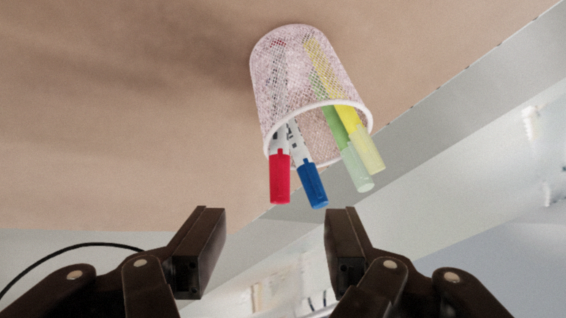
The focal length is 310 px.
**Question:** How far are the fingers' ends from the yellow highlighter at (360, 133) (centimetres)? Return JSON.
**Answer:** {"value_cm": 10.5}

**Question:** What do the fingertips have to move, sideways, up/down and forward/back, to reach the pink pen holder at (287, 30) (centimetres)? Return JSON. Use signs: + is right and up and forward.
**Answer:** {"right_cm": 0.3, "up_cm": 11.8, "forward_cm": 11.9}

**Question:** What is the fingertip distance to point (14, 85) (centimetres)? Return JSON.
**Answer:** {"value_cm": 24.5}

